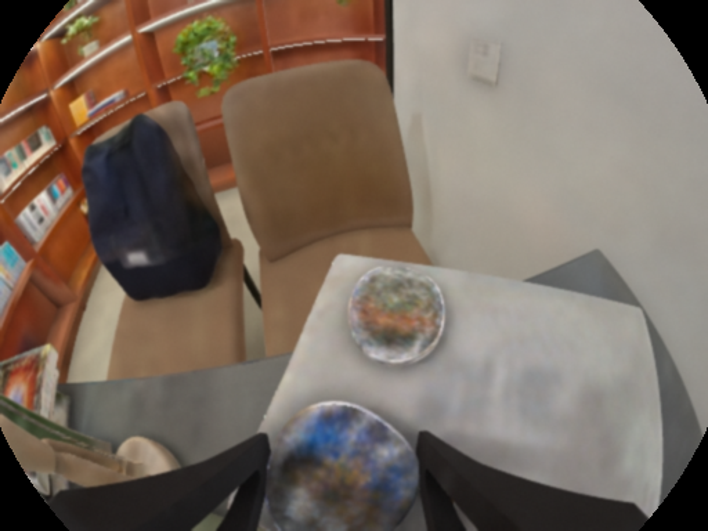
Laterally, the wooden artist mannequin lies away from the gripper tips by 0.147 meters to the left.
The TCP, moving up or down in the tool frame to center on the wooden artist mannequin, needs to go 0.084 meters down.
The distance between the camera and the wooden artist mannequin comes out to 0.120 meters.
